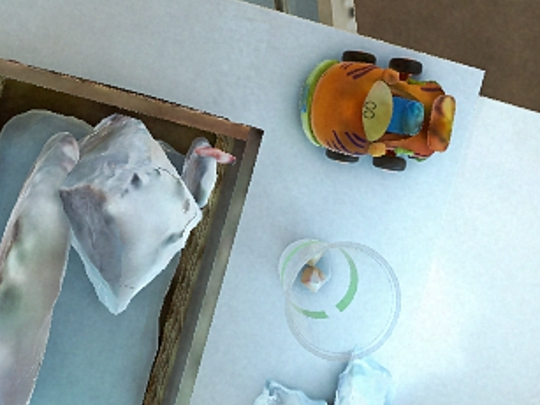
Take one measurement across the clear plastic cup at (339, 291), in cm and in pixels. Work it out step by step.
Physical size ≈ 9.2 cm
Opposite edges: (339, 241), (339, 360)
Size in the image = 360 − 241 = 119 px
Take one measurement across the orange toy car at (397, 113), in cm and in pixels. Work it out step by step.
Physical size ≈ 12.8 cm
Opposite edges: (301, 98), (453, 123)
Size in the image = √((453 − 301)² + (123 − 98)²) = 154 px
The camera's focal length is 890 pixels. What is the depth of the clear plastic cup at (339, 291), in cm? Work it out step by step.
Distance = focal length × physical size ÷ size in the image = 890 × 9.2 ÷ 119 = 68.8 cm
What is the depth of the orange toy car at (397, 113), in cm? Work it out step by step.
Distance = focal length × physical size ÷ size in the image = 890 × 12.8 ÷ 154 = 74.0 cm
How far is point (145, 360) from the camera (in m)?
0.623
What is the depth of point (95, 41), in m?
0.763
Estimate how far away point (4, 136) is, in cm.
60.9
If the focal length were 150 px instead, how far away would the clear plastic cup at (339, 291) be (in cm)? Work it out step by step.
Distance = focal length × physical size ÷ size in the image = 150 × 9.2 ÷ 119 = 11.6 cm
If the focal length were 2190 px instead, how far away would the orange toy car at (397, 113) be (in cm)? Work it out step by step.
Distance = focal length × physical size ÷ size in the image = 2190 × 12.8 ÷ 154 = 182.0 cm
